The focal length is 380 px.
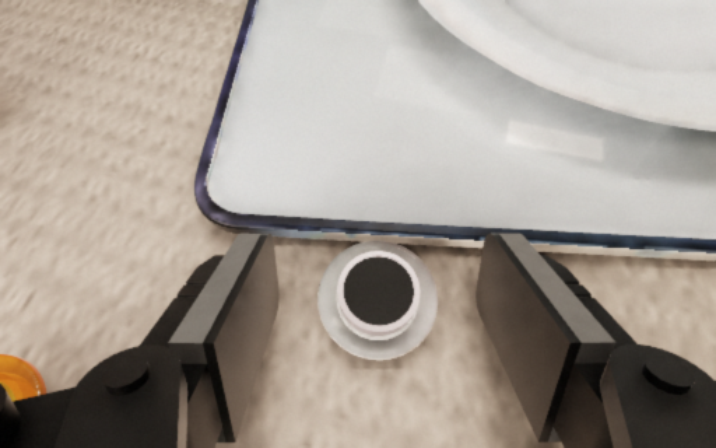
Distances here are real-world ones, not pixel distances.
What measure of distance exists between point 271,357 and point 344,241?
35 mm

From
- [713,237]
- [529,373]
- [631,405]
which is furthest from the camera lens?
[713,237]

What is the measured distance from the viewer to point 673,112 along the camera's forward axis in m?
0.098

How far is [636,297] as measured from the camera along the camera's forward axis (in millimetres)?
99

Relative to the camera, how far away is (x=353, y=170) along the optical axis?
0.111 metres

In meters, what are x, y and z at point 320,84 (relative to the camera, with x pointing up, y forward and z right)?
(0.046, 0.126, -0.012)

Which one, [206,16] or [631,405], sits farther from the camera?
[206,16]

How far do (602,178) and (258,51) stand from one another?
4.61 inches

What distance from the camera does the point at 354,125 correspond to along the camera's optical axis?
119 mm

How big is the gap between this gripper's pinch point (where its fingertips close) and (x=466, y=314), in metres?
0.026

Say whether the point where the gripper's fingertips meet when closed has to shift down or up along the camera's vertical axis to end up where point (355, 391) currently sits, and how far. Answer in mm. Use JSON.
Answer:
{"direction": "down", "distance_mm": 27}

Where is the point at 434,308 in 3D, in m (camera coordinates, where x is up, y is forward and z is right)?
(-0.021, 0.094, 0.019)

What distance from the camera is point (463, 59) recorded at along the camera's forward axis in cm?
13.1

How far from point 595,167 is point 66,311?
149mm

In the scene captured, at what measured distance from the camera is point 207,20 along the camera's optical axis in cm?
14.8

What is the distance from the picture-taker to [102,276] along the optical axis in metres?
0.103

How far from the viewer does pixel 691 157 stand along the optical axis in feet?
0.368

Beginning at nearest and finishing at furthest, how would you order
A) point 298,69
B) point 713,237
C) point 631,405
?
point 631,405
point 713,237
point 298,69

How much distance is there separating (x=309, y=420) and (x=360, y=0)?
5.58 inches

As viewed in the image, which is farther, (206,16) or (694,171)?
(206,16)

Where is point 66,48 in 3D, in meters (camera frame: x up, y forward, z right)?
(0.065, 0.141, -0.108)

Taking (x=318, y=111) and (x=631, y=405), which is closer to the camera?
(x=631, y=405)

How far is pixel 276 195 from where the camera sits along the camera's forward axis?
108mm

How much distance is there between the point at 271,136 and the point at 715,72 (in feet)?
0.454

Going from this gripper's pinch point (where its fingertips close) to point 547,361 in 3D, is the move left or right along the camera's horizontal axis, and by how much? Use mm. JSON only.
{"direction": "right", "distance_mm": 25}

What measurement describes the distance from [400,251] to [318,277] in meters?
0.023

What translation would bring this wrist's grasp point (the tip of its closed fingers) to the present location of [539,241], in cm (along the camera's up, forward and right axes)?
(0.8, 1.0, 4.2)
